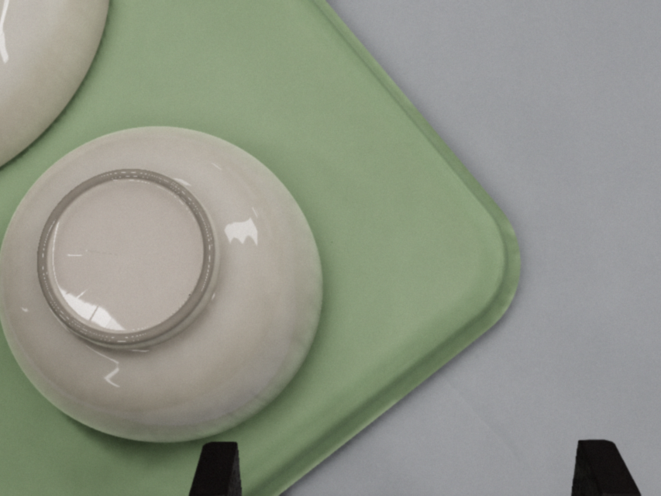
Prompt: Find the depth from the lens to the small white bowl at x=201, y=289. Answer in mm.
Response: 247 mm.

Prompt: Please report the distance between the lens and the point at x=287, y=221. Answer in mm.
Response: 277 mm.

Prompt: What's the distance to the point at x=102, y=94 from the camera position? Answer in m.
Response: 0.331 m.

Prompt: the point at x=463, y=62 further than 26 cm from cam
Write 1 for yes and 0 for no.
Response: 1

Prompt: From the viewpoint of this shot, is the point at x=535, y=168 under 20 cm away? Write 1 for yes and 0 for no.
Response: 0

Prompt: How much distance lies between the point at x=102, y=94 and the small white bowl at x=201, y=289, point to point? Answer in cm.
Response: 12.4 cm.

